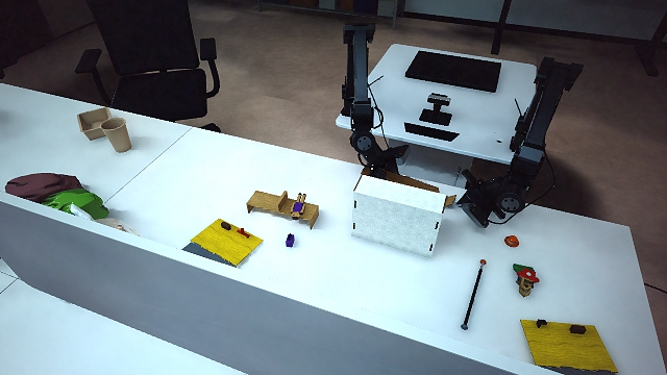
In camera coordinates, the shelf at x=268, y=202 has a depth of 107.5 centimetres.
The spot at pixel x=212, y=125 lies at a distance from the box at x=408, y=213 of about 203.2 centimetres.
Of the box at x=408, y=213 and the paper cup at x=120, y=131, nearest the camera position is the box.
The estimated depth of the spot at pixel x=119, y=363 from the camera is 78.6 centimetres.
The distance between the lens and the black rectangular panel at x=431, y=66 is 174.1 centimetres.
The distance of the paper cup at x=120, y=131 from the black rectangular panel at x=431, y=66 is about 127.4 centimetres.
From the viewpoint of this photo, the chair at x=152, y=39 is 217.7 centimetres away.
Seen from the camera, the spot at pixel x=502, y=235 lies at a depth of 103.6 centimetres.
